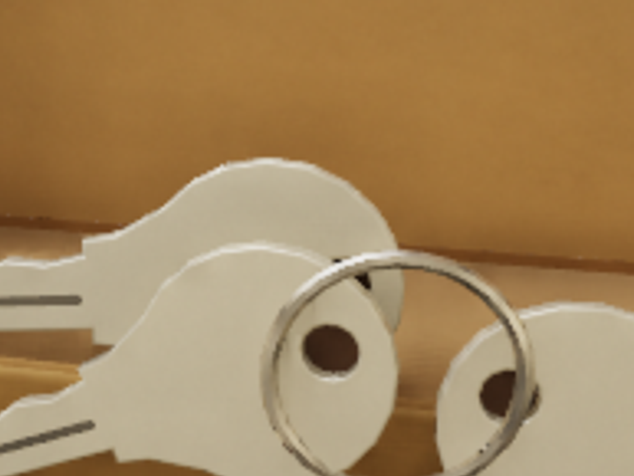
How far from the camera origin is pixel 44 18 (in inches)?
5.03

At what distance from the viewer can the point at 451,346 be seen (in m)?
0.106

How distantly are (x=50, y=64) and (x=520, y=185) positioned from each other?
0.056 meters

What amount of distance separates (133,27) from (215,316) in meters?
0.050

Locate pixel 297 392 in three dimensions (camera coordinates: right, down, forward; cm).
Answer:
(-0.2, 1.3, 9.1)

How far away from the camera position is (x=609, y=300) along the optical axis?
0.399 feet

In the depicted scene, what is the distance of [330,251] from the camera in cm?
9.0

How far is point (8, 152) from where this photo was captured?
0.433ft

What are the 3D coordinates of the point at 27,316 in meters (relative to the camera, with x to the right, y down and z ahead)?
(-0.025, 0.007, 0.093)

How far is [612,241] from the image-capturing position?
5.13 inches

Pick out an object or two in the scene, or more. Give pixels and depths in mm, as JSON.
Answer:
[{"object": "silver keys", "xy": [550, 392], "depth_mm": 91}]

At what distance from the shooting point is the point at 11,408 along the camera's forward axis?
96 mm

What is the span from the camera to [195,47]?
5.02 inches
